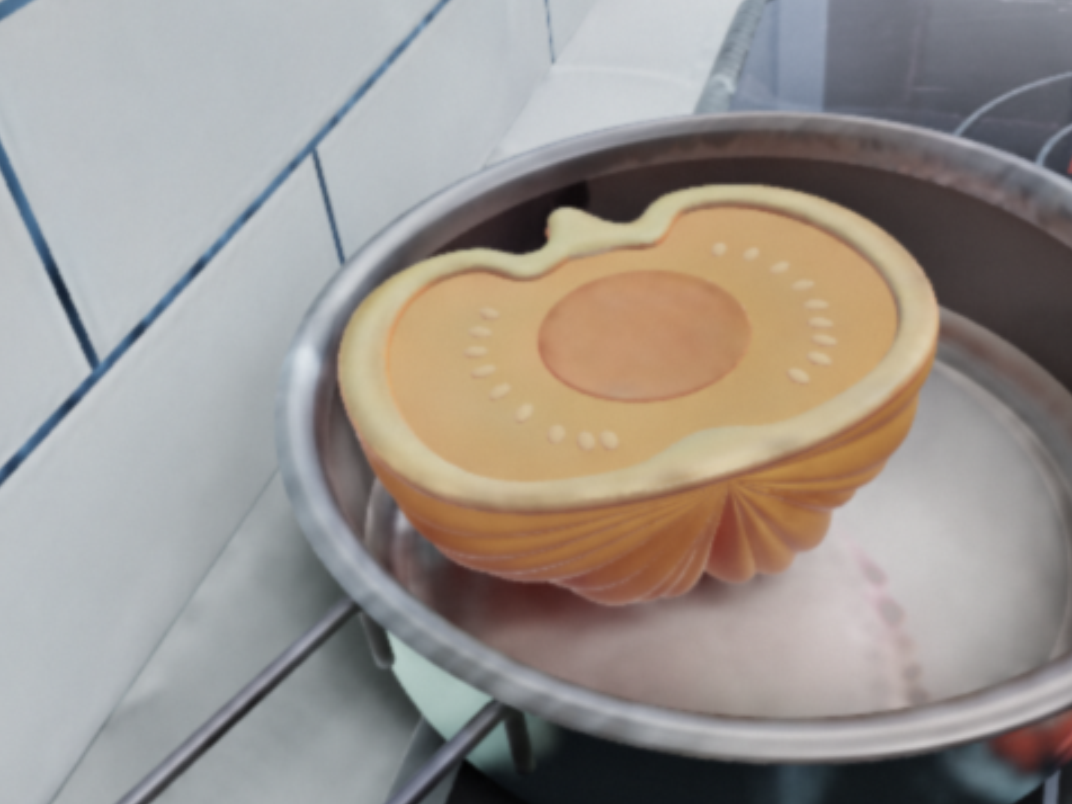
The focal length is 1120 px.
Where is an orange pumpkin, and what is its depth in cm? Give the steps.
Position in the image: (674, 404)
Endpoints: (360, 442), (936, 353)
Size in pixels = sqrt((936 - 360)^2 + (442 - 353)^2) = 583 px
Physical size ≈ 5.5 cm
Depth = focal length * physical size / size in pixels = 1120 * 5.5 / 583 = 10.6 cm
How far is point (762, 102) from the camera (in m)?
0.217
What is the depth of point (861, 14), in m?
0.244
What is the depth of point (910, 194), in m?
0.147
